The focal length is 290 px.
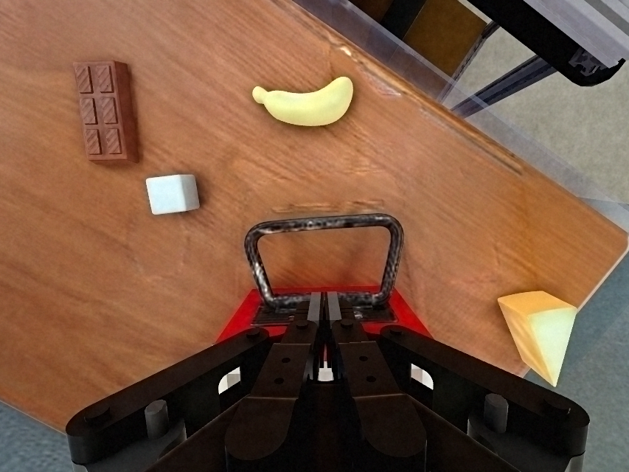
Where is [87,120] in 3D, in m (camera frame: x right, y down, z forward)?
(-0.155, -0.079, 0.201)

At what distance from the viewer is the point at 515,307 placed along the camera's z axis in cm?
20.5

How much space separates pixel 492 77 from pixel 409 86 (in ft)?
2.71

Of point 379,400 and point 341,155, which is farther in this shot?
point 341,155

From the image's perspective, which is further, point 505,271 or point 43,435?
point 43,435

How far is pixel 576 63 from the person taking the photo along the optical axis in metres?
0.22

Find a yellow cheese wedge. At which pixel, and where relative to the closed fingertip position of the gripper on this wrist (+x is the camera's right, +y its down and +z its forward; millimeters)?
(536, 327), offset (147, 21, 41)

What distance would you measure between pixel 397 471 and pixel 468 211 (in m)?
0.20

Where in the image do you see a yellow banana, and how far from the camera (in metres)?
(336, 99), 0.186 metres

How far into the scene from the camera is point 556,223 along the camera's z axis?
215mm

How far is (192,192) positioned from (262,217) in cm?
5.3

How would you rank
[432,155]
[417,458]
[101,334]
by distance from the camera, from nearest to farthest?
[417,458], [432,155], [101,334]

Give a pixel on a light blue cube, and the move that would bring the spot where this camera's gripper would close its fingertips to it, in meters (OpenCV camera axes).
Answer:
(184, 193), offset (-0.094, -0.070, 0.047)

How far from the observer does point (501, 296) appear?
0.23 meters

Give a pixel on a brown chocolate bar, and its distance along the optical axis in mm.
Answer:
(104,82), 197 mm

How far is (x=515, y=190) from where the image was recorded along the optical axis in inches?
8.34

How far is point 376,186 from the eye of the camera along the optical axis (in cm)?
21.4

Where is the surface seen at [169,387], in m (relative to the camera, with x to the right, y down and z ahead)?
(-0.040, 0.042, 0.081)

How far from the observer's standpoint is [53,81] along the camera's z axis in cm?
21.0

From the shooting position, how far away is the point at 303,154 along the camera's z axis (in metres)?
0.21

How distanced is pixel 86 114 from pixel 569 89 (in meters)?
1.13
